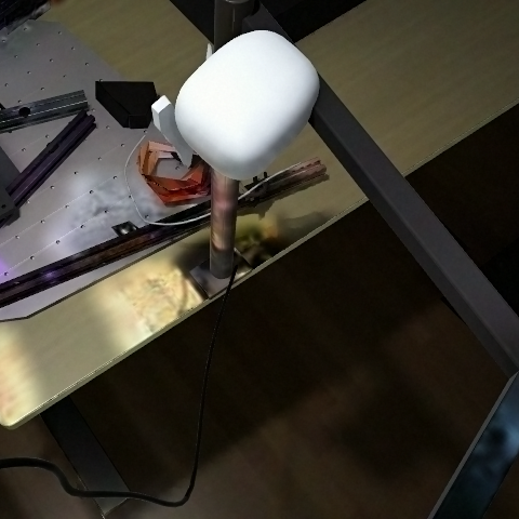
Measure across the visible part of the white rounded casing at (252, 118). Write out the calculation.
Real span ≈ 8.3 cm
Opposite edges: (198, 67), (285, 148)
Span in pixels = √((285 - 198)² + (148 - 67)²) = 119 px
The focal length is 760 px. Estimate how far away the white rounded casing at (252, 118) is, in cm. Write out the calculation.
Depth = focal length · real span / span in pixels = 760 · 8.3 / 119 = 53.0 cm
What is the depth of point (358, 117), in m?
1.135
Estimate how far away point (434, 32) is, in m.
1.206
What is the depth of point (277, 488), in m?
1.713
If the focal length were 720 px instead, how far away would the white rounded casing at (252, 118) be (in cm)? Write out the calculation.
Depth = focal length · real span / span in pixels = 720 · 8.3 / 119 = 50.2 cm
